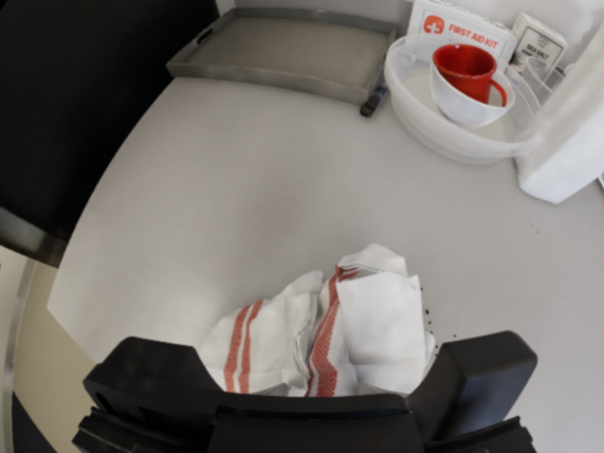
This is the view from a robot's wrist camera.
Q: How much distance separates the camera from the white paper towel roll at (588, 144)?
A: I'd estimate 18.6cm.
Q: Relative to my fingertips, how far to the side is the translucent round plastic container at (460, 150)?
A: 18.4cm to the right or so.
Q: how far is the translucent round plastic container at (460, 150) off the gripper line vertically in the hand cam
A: You need 14.2cm up.
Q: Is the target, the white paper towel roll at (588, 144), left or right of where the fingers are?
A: Right, no doubt.
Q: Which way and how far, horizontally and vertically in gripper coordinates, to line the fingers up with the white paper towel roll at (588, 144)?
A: It's 32.4cm to the right and 17.5cm up.
